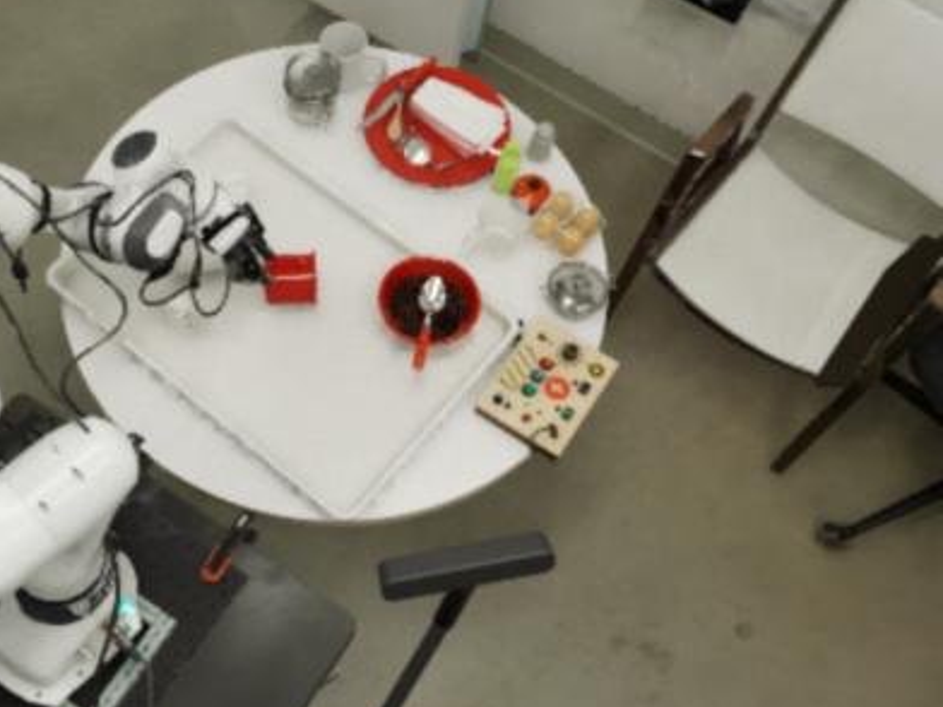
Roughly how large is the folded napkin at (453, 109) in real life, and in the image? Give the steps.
Actual size ≈ 16.5 cm
Edges: (421, 84), (494, 141)
Size in pixels = √((494 - 421)² + (141 - 84)²) = 93 px
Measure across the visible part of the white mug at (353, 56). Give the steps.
Actual size ≈ 11.5 cm
Edges: (336, 22), (366, 81)
Size in pixels = √((366 - 336)² + (81 - 22)²) = 66 px
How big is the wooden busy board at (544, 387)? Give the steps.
Actual size ≈ 15.0 cm
Edges: (505, 362), (586, 415)
Size in pixels = √((586 - 505)² + (415 - 362)²) = 97 px
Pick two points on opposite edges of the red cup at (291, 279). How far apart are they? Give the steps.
Actual size ≈ 7.7 cm
Edges: (291, 255), (291, 304)
Size in pixels = 304 - 255 = 49 px
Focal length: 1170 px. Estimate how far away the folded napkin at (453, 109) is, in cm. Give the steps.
Depth = focal length × actual size / size in pixels = 1170 × 16.5 / 93 = 207.6 cm
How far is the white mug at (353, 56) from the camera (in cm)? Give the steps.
Depth = focal length × actual size / size in pixels = 1170 × 11.5 / 66 = 203.9 cm
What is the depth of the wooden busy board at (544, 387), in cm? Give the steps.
Depth = focal length × actual size / size in pixels = 1170 × 15.0 / 97 = 180.9 cm
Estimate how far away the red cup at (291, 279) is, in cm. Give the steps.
Depth = focal length × actual size / size in pixels = 1170 × 7.7 / 49 = 183.9 cm
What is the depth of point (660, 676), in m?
2.402
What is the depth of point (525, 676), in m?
2.394
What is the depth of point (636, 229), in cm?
284.5
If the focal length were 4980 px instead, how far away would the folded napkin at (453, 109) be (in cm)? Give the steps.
Depth = focal length × actual size / size in pixels = 4980 × 16.5 / 93 = 883.5 cm
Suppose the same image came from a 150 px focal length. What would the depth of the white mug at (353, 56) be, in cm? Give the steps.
Depth = focal length × actual size / size in pixels = 150 × 11.5 / 66 = 26.1 cm
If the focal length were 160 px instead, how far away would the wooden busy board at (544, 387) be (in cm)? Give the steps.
Depth = focal length × actual size / size in pixels = 160 × 15.0 / 97 = 24.7 cm
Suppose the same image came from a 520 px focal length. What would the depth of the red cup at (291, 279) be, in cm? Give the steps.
Depth = focal length × actual size / size in pixels = 520 × 7.7 / 49 = 81.7 cm
